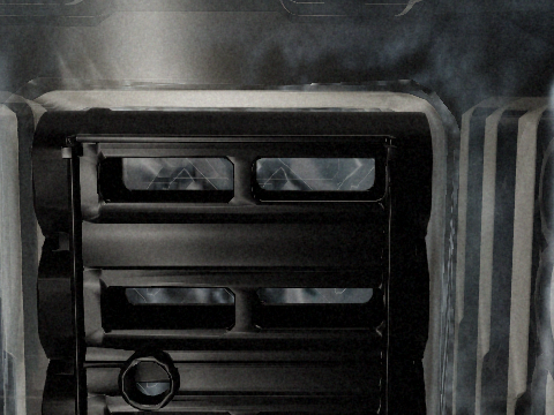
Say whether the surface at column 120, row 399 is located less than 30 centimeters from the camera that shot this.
Yes.
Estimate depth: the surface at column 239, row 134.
13.7 centimeters.
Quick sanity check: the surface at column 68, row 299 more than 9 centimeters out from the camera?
Yes.
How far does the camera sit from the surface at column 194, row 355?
14.1 centimeters.
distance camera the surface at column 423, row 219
13.8 centimeters.
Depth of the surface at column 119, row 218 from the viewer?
13.9 centimeters.
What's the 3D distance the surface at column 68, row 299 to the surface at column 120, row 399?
1.9 centimeters.
